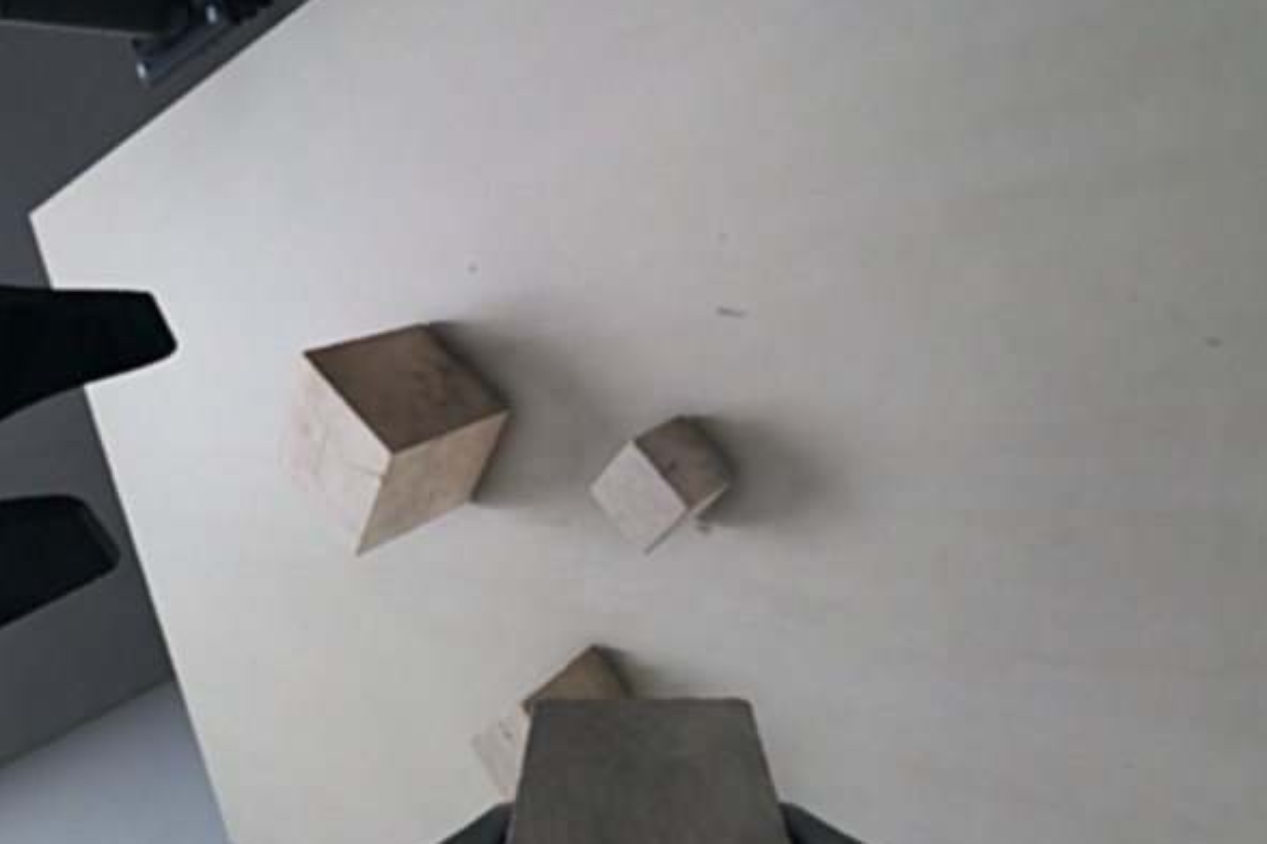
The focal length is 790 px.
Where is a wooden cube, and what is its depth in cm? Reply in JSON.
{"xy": [361, 443], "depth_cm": 38.1}
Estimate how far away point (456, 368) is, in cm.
43.6
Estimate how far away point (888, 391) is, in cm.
30.1
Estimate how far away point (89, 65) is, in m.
1.429
